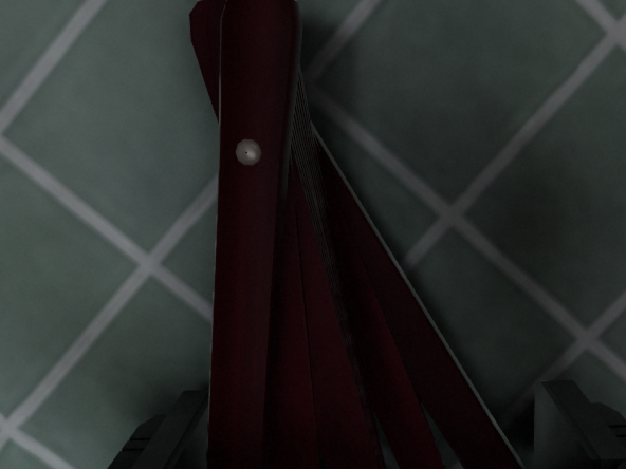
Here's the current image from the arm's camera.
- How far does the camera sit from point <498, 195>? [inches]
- 5.7in.
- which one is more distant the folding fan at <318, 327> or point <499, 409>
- Point <499, 409>.
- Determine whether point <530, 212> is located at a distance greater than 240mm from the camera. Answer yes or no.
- No.
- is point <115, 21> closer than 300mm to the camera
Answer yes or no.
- Yes.
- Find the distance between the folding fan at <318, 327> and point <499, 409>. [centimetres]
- 5.1cm.
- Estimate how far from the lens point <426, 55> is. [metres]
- 0.139m.
